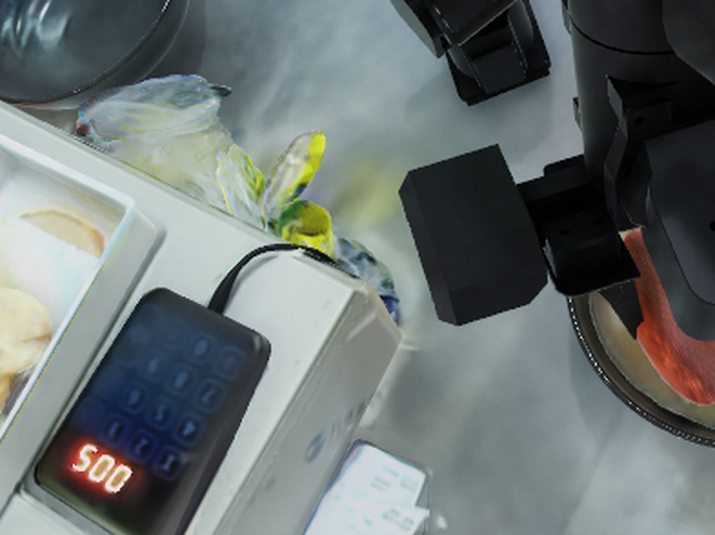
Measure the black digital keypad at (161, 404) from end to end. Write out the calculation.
Actual span ≈ 12.7 cm
Opposite edges: (100, 527), (209, 309)
Span in pixels = √((209 - 100)² + (527 - 309)²) = 244 px
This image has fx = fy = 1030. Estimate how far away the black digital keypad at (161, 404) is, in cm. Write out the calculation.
Distance from the camera = focal length · actual span / span in pixels = 1030 · 12.7 / 244 = 53.6 cm
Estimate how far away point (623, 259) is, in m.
0.36
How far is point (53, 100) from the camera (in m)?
0.71
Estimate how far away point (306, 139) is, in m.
0.68
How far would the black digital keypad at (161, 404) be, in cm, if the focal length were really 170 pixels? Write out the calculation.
Distance from the camera = focal length · actual span / span in pixels = 170 · 12.7 / 244 = 8.8 cm
